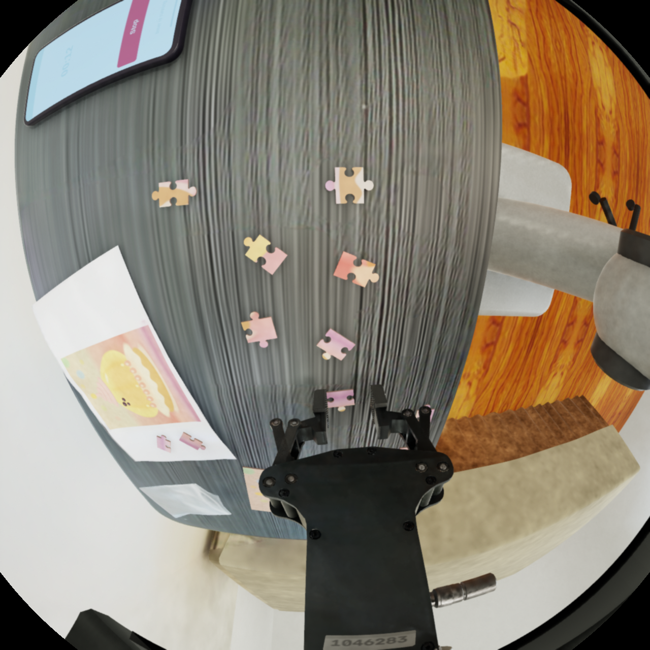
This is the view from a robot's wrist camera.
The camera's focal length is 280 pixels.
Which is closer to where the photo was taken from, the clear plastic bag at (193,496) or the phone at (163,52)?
The phone, by the look of it.
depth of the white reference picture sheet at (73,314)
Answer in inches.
I'd say 6.8 inches.
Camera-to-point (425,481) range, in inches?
4.2 inches or so.
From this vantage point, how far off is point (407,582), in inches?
2.6 inches, roughly.
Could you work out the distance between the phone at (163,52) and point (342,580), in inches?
About 10.7 inches, straight-line.
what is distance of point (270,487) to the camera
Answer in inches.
About 4.4 inches from the camera.
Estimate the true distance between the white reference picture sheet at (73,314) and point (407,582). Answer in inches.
About 11.2 inches apart.
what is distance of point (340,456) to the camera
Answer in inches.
Its depth is about 4.9 inches.
